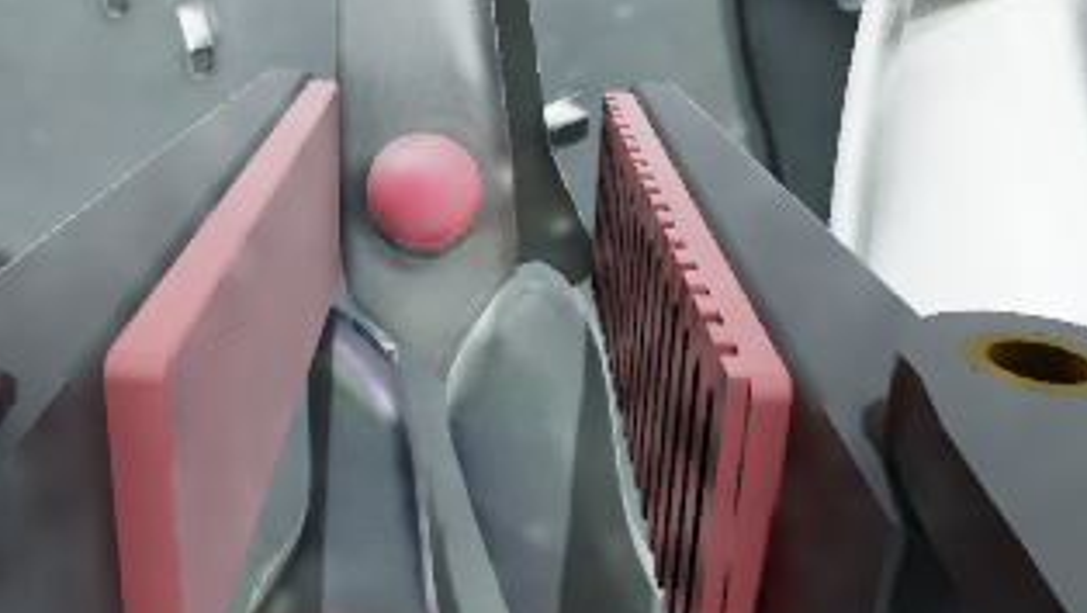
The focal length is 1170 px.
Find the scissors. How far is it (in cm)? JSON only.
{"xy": [420, 212], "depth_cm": 12.1}
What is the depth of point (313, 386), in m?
0.125
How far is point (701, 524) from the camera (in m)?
0.062
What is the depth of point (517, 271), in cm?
12.5
